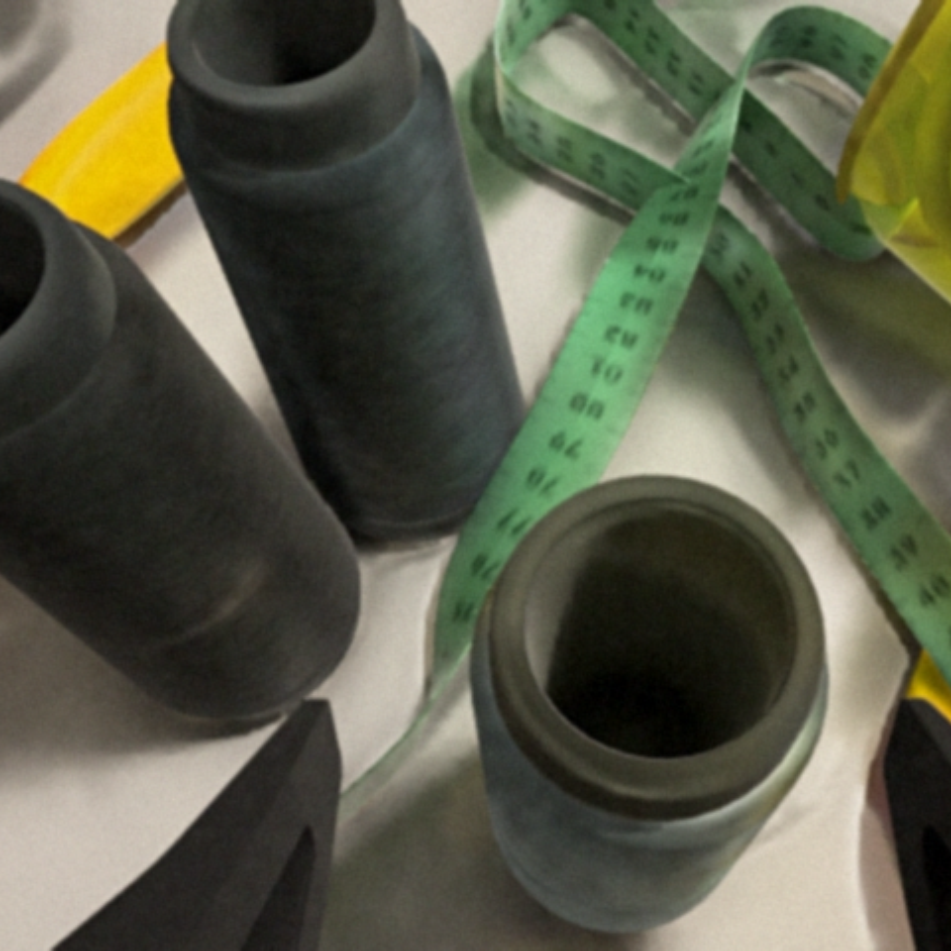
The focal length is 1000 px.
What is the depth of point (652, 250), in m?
0.231
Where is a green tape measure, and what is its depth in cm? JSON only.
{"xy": [823, 424], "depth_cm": 22.1}
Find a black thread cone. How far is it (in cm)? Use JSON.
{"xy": [109, 419], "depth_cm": 11.7}
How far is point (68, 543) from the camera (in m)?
0.128
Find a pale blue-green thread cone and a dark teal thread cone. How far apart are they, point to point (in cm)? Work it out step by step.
Pale blue-green thread cone: pixel (583, 704), depth ≈ 15.8 cm
Dark teal thread cone: pixel (369, 185), depth ≈ 13.2 cm
Gap across the image ≈ 8.0 cm
Depth gap = 15.8 − 13.2 = 2.6 cm
Straight-line distance = √(gap across the image² + depth gap²) = √(8.0² + 2.6²) = 8.4 cm
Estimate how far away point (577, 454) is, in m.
0.211
